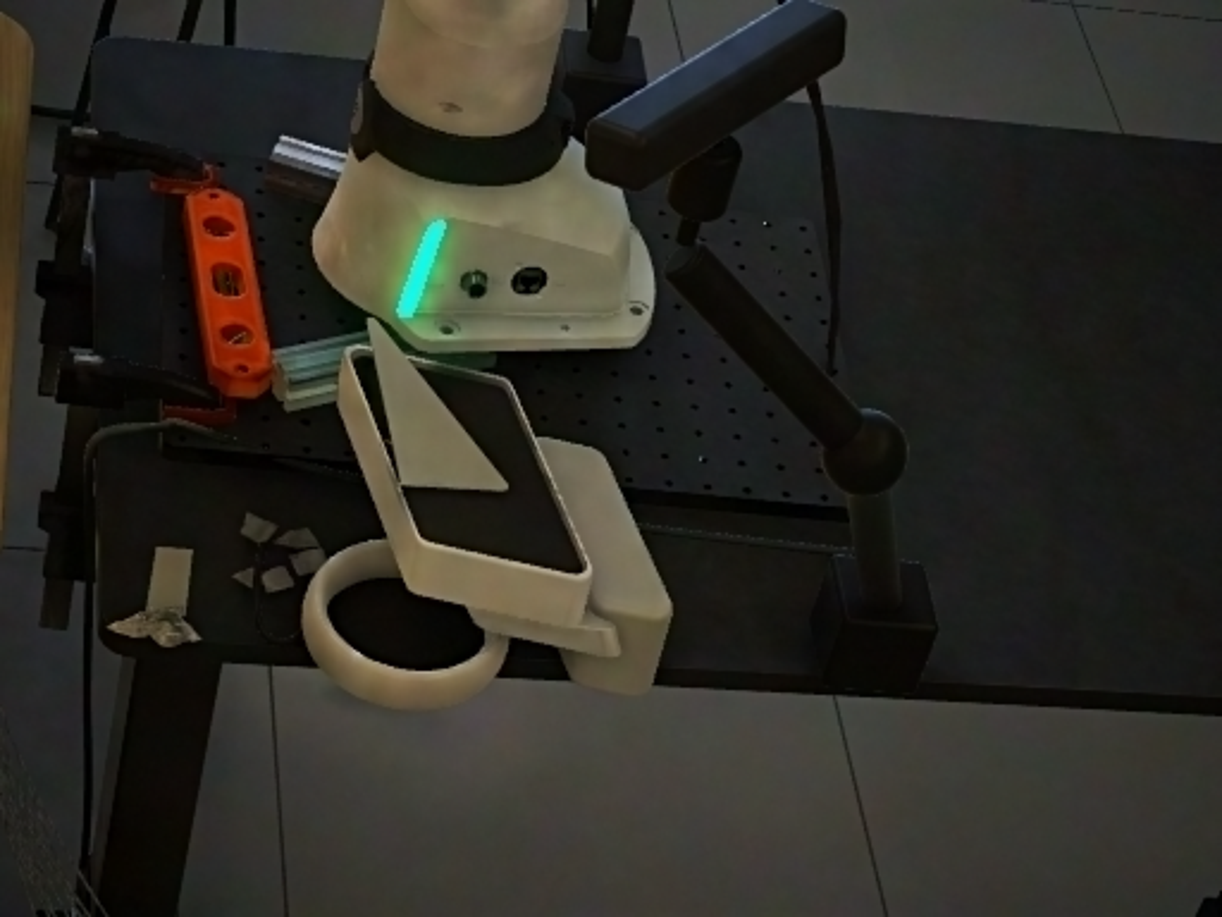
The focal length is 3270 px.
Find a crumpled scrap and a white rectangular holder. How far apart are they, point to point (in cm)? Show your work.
Crumpled scrap: pixel (156, 624), depth ≈ 187.9 cm
White rectangular holder: pixel (502, 545), depth ≈ 185.2 cm
Offset across the image ≈ 20.5 cm
Depth offset = 187.9 − 185.2 = 2.7 cm
Total distance = √(offset across the image² + depth offset²) = √(20.5² + 2.7²) = 20.7 cm
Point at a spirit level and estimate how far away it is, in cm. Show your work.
Pixel: (225, 318)
Edge pixels: (195, 298), (257, 288)
Apparent size = √((257 − 195)² + (298 − 288)²) = 63 px
Actual size ≈ 4.0 cm
Depth = focal length × actual size / apparent size = 3270 × 4.0 / 63 = 207.6 cm
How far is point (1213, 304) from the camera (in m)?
2.34
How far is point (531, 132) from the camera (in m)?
2.01
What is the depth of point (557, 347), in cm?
207.9
